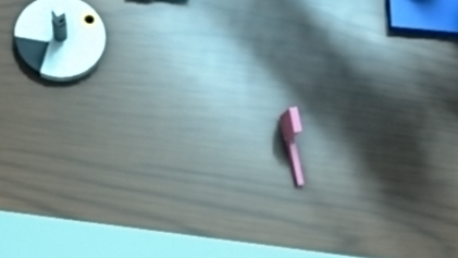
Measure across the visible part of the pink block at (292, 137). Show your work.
Actual size ≈ 7.4 cm
Opposite edges: (287, 109), (302, 184)
Apparent size = sqrt((302 - 287)^2 + (184 - 109)^2) = 76 px
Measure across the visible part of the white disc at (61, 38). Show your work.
Actual size ≈ 8.5 cm
Opposite edges: (15, 38), (105, 38)
Apparent size = 105 - 15 = 90 px
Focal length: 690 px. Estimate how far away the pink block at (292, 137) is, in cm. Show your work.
Distance from the camera = focal length * actual size / apparent size = 690 * 7.4 / 76 = 67.2 cm
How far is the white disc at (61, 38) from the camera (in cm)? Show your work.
Distance from the camera = focal length * actual size / apparent size = 690 * 8.5 / 90 = 65.2 cm
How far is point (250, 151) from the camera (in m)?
0.677
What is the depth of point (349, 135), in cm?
69.7
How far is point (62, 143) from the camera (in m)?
0.651
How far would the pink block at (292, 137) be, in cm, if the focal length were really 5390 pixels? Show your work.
Distance from the camera = focal length * actual size / apparent size = 5390 * 7.4 / 76 = 524.8 cm
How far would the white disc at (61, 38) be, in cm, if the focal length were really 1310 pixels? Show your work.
Distance from the camera = focal length * actual size / apparent size = 1310 * 8.5 / 90 = 123.7 cm
